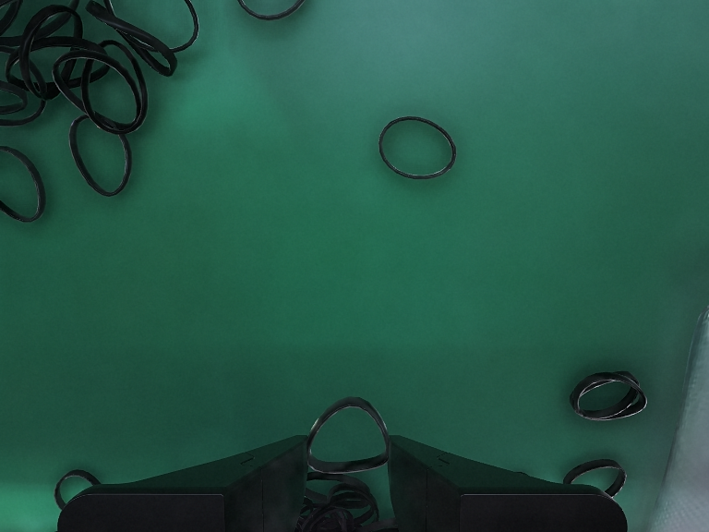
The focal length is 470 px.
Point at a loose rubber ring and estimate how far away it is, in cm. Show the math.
Position in the image: (337, 469)
Edge pixels: (309, 435), (388, 435)
Apparent size = 388 - 309 = 79 px
True size: about 2.4 cm
Distance = focal length * true size / apparent size = 470 * 2.4 / 79 = 14.3 cm
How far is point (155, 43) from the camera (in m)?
0.153
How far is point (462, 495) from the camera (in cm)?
8.0
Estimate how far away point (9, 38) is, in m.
0.163
